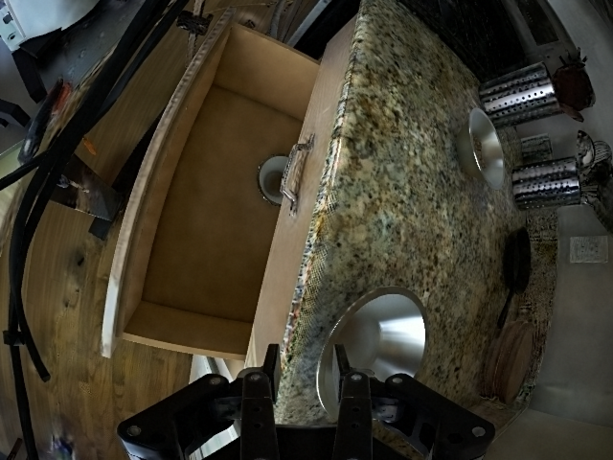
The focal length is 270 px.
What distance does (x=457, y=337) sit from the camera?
0.362 meters

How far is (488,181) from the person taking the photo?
13.14 inches

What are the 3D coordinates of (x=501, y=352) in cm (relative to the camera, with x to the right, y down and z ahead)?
(39.7, 24.9, 39.9)

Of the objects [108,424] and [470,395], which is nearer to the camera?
[470,395]

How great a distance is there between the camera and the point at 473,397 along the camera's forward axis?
0.413m

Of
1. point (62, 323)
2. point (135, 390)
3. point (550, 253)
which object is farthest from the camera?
point (135, 390)

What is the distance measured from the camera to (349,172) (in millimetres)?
267

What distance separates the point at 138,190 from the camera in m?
0.329

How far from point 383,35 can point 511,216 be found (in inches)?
19.15

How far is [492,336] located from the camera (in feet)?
1.441

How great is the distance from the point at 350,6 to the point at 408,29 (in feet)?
0.470

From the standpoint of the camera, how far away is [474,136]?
1.273 feet

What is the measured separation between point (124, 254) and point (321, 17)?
58.8 centimetres

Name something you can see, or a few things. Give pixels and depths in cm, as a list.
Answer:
- black stove cooktop (481, 70): 45.1 cm
- brown round board (511, 367): 35.4 cm
- silver utensil holder (540, 72): 31.0 cm
- silver metal bowl (493, 172): 38.5 cm

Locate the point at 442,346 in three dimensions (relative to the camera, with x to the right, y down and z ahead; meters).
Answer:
(0.208, 0.178, 0.342)

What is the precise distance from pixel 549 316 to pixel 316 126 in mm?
693

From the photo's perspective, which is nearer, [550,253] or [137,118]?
[550,253]

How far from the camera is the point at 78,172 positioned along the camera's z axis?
386mm
